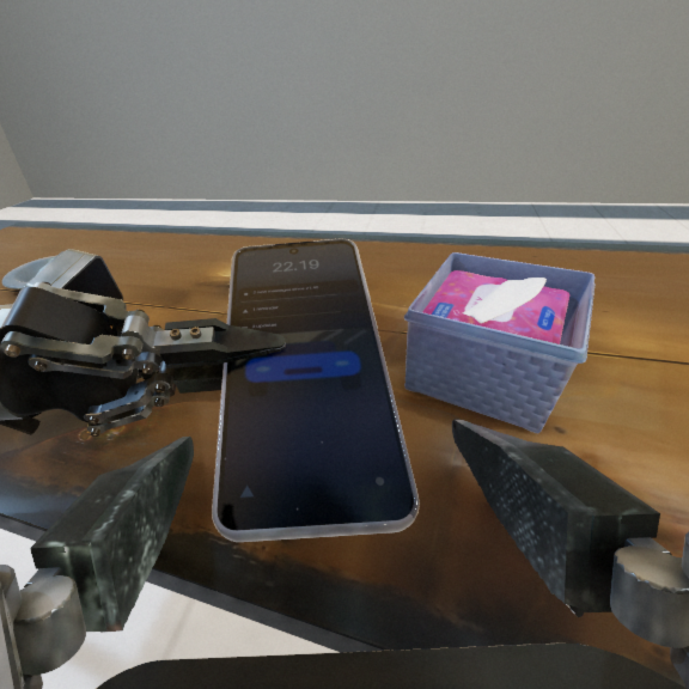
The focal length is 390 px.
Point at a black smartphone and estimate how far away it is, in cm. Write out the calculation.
Position in the image: (311, 409)
Endpoints: (221, 394), (390, 384)
Span in the image = sqrt((390 - 221)**2 + (394 - 384)**2) = 169 px
Real span ~ 8.0 cm
Depth = focal length * real span / span in the image = 390 * 8.0 / 169 = 18.5 cm
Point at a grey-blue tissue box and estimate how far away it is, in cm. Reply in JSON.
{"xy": [531, 392], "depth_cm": 29.5}
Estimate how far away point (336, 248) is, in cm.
24.6
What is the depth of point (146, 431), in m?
0.350
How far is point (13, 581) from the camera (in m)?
0.062
